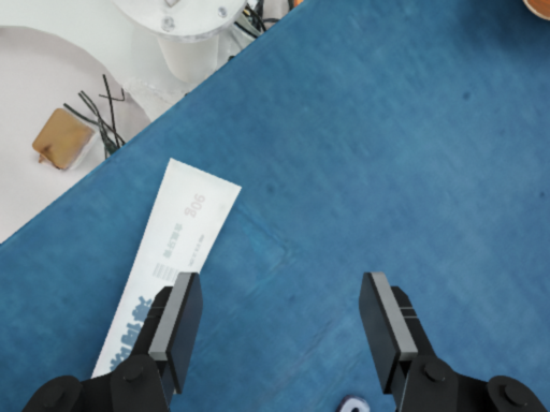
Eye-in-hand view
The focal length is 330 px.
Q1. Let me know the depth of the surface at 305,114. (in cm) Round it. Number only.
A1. 24

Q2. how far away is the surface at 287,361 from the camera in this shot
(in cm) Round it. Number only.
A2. 26

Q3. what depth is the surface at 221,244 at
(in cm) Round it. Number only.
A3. 24

